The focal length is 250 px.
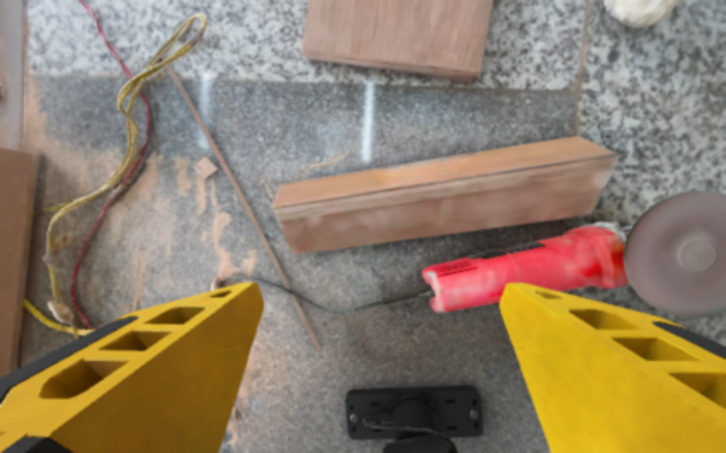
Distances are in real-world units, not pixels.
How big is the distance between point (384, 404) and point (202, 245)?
376mm

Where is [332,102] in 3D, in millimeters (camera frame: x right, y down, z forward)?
(-46, -188, 374)

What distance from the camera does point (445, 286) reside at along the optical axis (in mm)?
313

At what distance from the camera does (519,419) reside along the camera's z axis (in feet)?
1.218

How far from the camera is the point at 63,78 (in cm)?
40.4

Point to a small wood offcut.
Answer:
[206, 171]

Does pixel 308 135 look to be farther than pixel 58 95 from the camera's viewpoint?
No

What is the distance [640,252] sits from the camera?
255 mm

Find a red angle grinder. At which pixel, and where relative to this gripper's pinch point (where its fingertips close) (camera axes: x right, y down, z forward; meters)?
(671,262), offset (0.308, 0.011, 0.155)

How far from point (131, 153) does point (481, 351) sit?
60.6 cm

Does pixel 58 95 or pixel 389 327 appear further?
pixel 58 95

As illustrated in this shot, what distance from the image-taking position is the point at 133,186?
1.319ft

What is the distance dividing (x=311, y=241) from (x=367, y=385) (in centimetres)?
24.5

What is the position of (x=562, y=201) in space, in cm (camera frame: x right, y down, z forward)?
(26.0, -3.2, 32.2)

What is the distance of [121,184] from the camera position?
0.394 metres

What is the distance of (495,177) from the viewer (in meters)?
0.298

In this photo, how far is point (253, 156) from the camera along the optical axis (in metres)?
0.386

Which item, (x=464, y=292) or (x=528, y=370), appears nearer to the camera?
(x=528, y=370)

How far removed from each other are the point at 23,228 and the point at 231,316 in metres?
0.591
